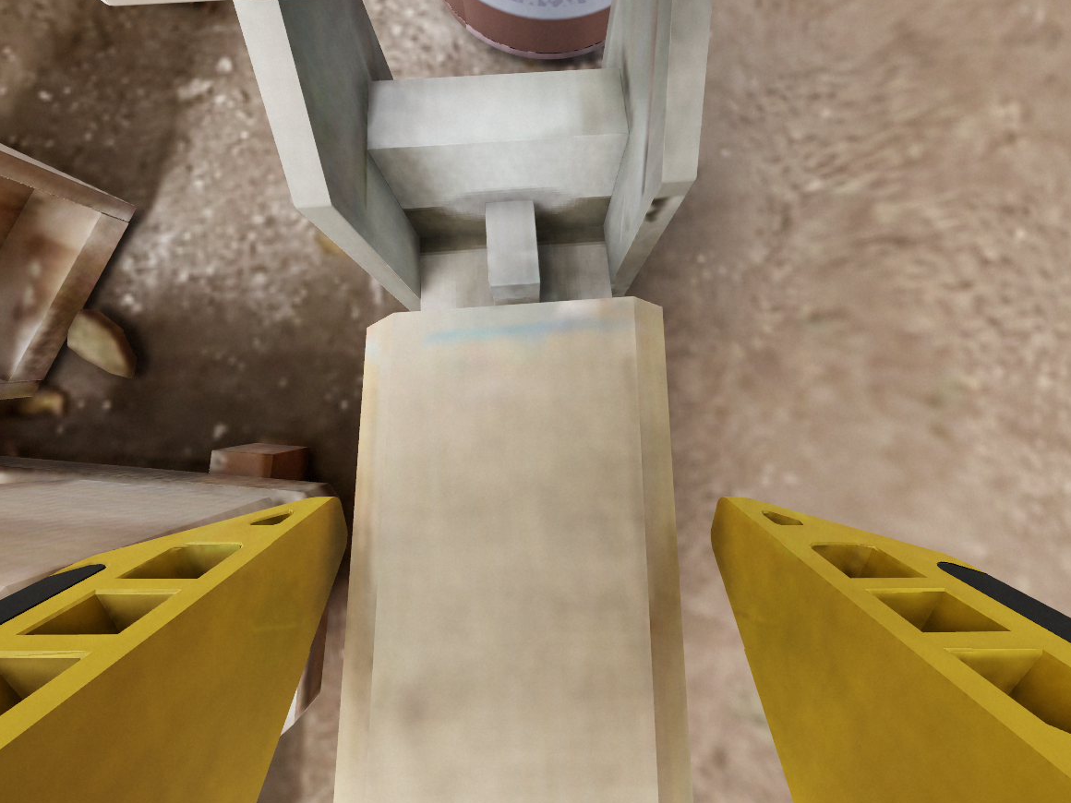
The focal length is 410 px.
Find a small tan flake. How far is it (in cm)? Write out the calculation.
Pixel: (102, 338)
Opposite edges: (72, 322), (136, 364)
Size in pixels = sqrt((136 - 72)^2 + (364 - 322)^2) = 77 px
Physical size ≈ 3.4 cm
Distance from the camera = focal length * physical size / size in pixels = 410 * 3.4 / 77 = 18.1 cm
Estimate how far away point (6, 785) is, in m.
0.035
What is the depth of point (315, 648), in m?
0.145
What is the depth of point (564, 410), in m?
0.084
